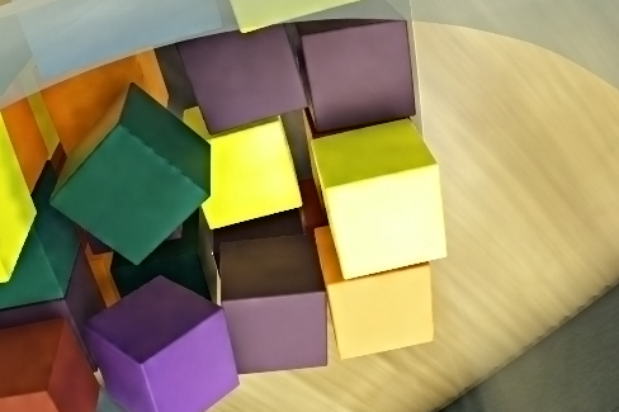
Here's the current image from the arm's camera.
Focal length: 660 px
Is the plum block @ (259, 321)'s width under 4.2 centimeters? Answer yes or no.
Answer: Yes
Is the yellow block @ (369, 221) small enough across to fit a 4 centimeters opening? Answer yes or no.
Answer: Yes
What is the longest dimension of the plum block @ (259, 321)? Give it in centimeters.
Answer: 3.4 centimeters
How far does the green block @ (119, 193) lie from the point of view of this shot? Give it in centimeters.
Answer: 13.8 centimeters
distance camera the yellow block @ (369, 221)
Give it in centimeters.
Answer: 14.2 centimeters
